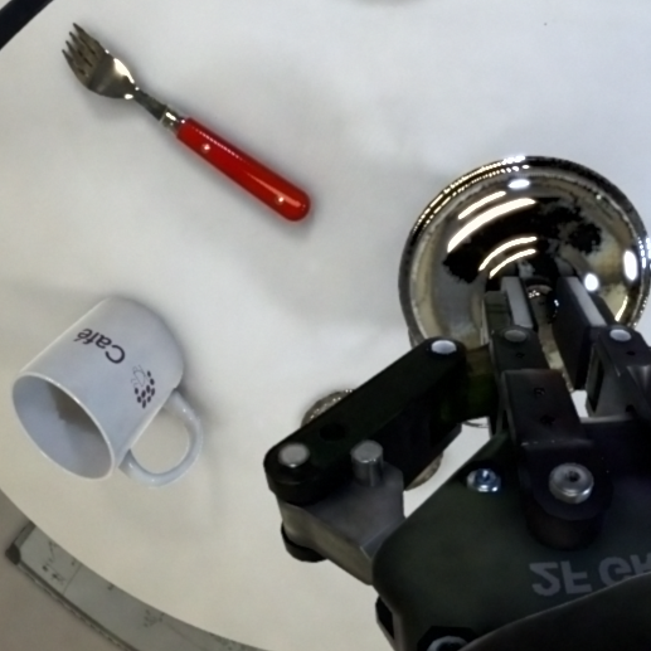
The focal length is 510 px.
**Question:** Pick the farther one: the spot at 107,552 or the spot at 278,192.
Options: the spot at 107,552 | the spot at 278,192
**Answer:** the spot at 107,552

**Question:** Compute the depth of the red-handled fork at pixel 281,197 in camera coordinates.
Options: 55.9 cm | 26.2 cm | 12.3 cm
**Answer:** 26.2 cm

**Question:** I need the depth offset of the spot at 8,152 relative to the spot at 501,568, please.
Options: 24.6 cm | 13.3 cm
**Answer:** 24.6 cm

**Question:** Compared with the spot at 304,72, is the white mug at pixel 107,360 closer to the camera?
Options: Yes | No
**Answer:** No

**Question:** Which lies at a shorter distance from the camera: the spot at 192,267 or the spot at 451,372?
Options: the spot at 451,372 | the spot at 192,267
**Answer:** the spot at 451,372

